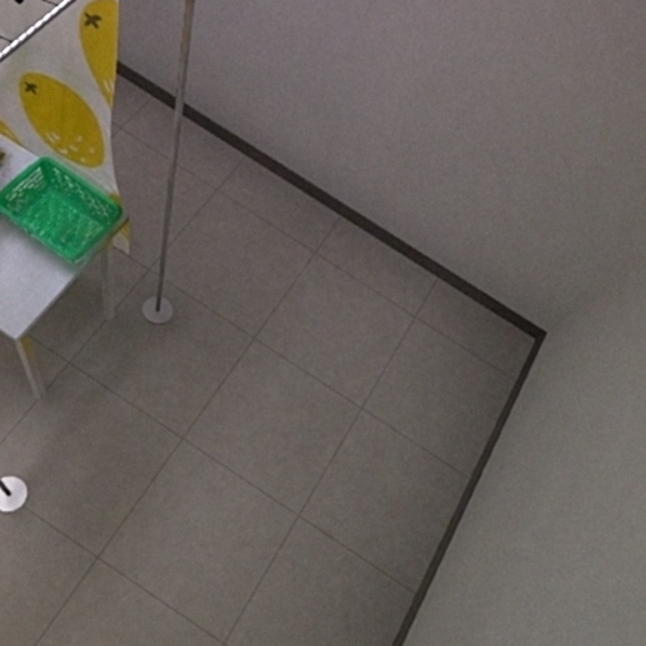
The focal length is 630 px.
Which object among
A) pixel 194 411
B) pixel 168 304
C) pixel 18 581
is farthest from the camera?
pixel 168 304

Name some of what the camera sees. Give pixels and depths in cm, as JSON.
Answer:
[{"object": "green basket", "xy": [30, 203], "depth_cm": 212.9}]

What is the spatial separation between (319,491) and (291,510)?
15.6 centimetres

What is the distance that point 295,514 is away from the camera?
8.706 feet

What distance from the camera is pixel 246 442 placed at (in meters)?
2.737

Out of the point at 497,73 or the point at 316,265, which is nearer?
the point at 497,73

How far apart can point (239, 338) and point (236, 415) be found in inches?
15.05

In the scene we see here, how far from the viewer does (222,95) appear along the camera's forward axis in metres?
3.237

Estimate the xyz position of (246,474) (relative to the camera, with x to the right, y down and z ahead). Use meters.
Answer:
(-0.329, 0.656, 2.670)

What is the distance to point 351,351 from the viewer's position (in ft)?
10.162

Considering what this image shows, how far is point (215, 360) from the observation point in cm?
287.0

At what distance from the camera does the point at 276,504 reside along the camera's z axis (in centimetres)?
264.9

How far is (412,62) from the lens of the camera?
2654mm

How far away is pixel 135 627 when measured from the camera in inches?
89.30

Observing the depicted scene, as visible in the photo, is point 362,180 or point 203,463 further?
point 362,180

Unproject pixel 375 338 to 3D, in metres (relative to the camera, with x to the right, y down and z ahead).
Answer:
(0.250, 0.083, 3.170)

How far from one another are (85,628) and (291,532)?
90.2 centimetres

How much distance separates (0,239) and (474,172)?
1.939 metres
